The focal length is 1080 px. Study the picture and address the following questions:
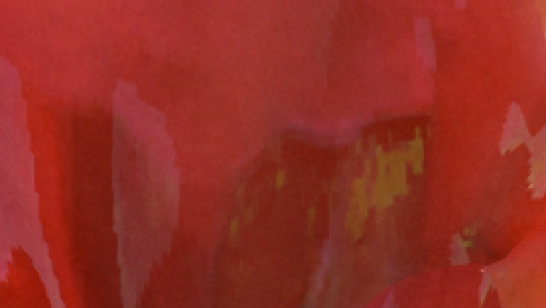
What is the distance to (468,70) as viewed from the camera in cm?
32.1

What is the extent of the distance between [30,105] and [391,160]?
109 mm

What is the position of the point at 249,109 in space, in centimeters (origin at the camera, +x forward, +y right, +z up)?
(29.8, -0.7, 1.2)

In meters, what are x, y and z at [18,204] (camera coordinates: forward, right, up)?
(0.262, -0.062, -0.012)

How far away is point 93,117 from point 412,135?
97 mm

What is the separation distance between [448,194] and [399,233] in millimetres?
20

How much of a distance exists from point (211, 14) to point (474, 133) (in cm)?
9.0

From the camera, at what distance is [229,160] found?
0.987 ft

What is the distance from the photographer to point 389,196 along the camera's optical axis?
0.319 meters

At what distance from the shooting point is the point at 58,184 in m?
0.274

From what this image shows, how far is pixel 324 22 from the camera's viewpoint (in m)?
0.297

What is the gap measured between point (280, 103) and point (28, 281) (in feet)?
0.285

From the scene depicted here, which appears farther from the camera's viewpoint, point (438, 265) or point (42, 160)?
point (438, 265)

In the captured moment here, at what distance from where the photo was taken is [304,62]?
0.979 feet

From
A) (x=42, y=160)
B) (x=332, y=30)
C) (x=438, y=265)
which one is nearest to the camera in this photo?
(x=42, y=160)

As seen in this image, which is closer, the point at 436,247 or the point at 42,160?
the point at 42,160

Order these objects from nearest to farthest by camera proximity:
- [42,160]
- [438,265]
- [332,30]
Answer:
[42,160] → [332,30] → [438,265]

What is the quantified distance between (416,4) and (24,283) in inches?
5.36

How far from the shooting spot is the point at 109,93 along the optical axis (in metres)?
0.278

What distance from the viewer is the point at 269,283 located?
1.032 ft

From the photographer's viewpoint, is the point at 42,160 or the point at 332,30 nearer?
the point at 42,160

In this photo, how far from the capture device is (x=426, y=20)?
31.2cm

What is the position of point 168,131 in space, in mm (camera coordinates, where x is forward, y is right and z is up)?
(291, -28, 6)
